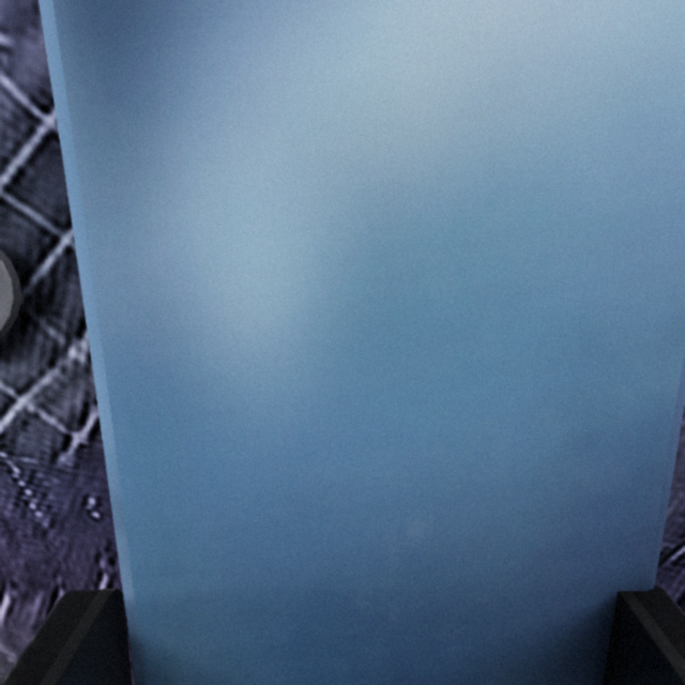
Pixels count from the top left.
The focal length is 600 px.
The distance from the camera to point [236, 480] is seven centimetres.
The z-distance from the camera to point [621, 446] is seven centimetres.
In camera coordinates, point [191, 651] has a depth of seven centimetres.
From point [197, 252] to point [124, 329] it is one centimetre.
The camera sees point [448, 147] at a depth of six centimetres.
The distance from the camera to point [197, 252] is six centimetres.
